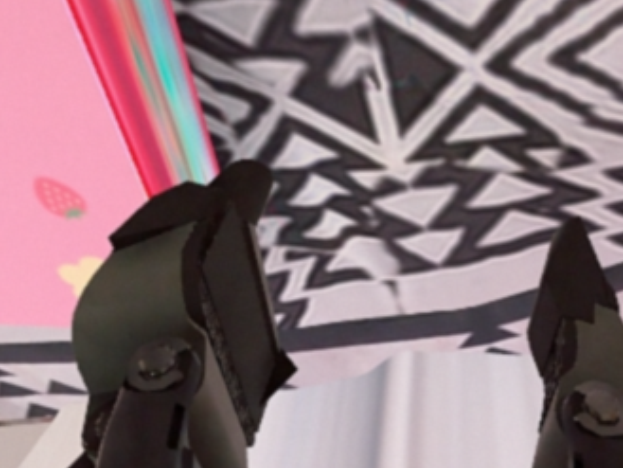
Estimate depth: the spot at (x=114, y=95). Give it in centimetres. Roughly 18.9 cm.
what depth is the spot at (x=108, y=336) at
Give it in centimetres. About 9.0 cm.
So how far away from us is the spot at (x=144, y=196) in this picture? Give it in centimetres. Its depth is about 21.2 cm.
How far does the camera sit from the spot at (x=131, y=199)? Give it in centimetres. Approximately 21.2 cm.
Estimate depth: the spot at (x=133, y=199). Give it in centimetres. About 21.2 cm.
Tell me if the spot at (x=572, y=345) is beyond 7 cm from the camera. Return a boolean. true
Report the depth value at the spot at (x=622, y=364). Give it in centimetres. I'd say 8.8 cm.
